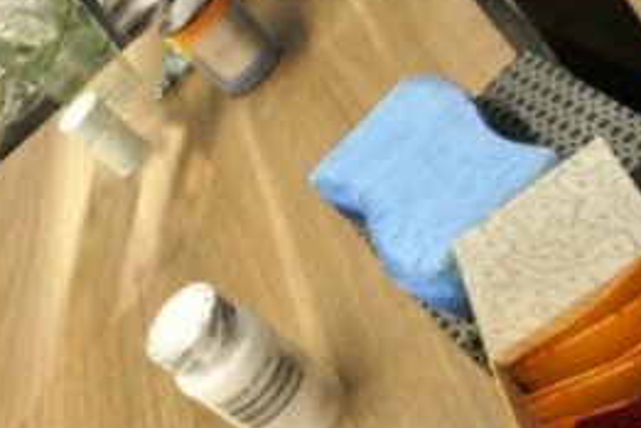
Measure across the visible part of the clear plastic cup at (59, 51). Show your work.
Physical span ≈ 10.7 cm
Endpoints: (22, 17), (128, 115)
Span in pixels = sqrt((128 - 22)^2 + (115 - 17)^2) = 144 px
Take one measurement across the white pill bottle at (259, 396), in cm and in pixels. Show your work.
Physical span ≈ 4.5 cm
Endpoints: (236, 427), (298, 346)
Span in pixels = sqrt((298 - 236)^2 + (427 - 346)^2) = 102 px
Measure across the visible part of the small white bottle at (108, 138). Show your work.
Physical span ≈ 6.2 cm
Endpoints: (71, 104), (139, 166)
Span in pixels = sqrt((139 - 71)^2 + (166 - 104)^2) = 92 px
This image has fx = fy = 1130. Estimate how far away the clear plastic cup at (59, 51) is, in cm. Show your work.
Depth = focal length * physical span / span in pixels = 1130 * 10.7 / 144 = 84.0 cm
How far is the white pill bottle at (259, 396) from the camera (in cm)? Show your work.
Depth = focal length * physical span / span in pixels = 1130 * 4.5 / 102 = 49.9 cm
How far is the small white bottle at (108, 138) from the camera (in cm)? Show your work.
Depth = focal length * physical span / span in pixels = 1130 * 6.2 / 92 = 76.2 cm
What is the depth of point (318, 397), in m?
0.505
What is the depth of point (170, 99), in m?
0.840
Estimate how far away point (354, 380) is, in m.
0.523
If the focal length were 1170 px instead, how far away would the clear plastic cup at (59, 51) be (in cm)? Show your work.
Depth = focal length * physical span / span in pixels = 1170 * 10.7 / 144 = 86.9 cm
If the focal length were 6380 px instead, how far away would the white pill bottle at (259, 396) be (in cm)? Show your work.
Depth = focal length * physical span / span in pixels = 6380 * 4.5 / 102 = 281.5 cm
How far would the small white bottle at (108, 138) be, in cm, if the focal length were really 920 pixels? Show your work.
Depth = focal length * physical span / span in pixels = 920 * 6.2 / 92 = 62.0 cm
